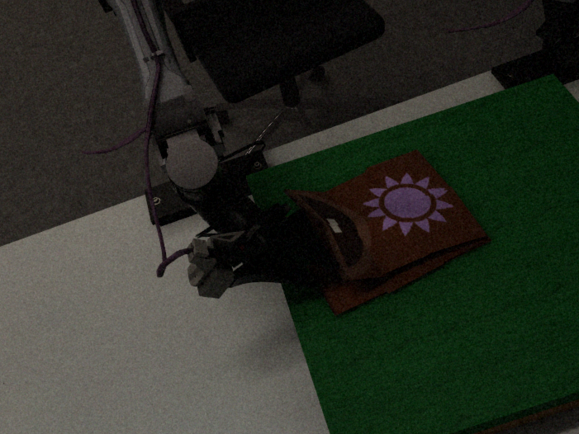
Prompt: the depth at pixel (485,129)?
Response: Approximately 104.9 centimeters

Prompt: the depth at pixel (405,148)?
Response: Approximately 105.3 centimeters

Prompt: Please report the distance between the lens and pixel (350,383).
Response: Approximately 84.2 centimeters

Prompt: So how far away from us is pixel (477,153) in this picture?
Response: Approximately 102.2 centimeters

